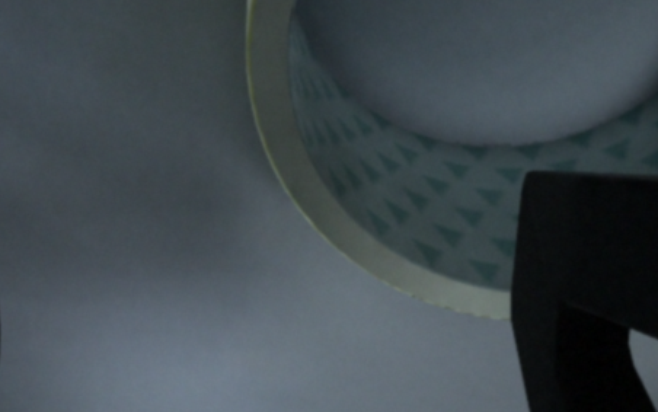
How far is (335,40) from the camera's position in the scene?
204 mm

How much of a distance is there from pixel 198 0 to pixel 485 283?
0.067 meters

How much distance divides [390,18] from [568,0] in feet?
0.097

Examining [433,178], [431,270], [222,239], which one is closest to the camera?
[431,270]

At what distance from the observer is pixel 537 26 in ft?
0.670

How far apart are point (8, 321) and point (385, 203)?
0.090 m

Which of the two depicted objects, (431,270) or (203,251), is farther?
(203,251)

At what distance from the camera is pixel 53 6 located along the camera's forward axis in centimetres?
19.8

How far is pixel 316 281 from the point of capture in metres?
0.230

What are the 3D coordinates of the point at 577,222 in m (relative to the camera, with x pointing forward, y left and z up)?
(0.089, -0.018, -0.001)

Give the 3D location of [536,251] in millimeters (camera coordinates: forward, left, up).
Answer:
(101, -17, -4)

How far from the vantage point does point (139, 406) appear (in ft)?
0.802

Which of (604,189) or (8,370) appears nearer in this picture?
(604,189)

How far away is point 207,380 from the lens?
242 millimetres

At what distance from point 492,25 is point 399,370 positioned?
7.6 cm

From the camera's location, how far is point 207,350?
9.35 inches

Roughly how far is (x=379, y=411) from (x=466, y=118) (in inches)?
2.71

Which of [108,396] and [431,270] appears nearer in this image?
[431,270]

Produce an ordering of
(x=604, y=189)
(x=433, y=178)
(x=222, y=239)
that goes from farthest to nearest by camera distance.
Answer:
(x=222, y=239) > (x=433, y=178) > (x=604, y=189)

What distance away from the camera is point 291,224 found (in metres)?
0.223

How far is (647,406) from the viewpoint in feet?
0.302

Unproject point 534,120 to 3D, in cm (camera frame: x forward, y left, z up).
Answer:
(21.4, -3.6, 1.5)

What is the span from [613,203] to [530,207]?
0.85 inches
